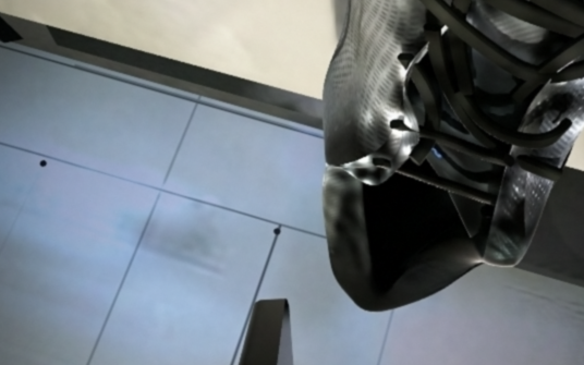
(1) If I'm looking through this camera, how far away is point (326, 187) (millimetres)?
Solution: 311 millimetres.
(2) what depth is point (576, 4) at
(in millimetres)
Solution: 176 millimetres.
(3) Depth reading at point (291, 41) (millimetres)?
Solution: 370 millimetres.
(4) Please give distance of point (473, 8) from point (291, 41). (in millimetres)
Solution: 180 millimetres.
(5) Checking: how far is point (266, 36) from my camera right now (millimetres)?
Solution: 373 millimetres.
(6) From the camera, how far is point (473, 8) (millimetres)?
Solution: 199 millimetres.
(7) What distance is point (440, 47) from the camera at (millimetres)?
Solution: 202 millimetres.
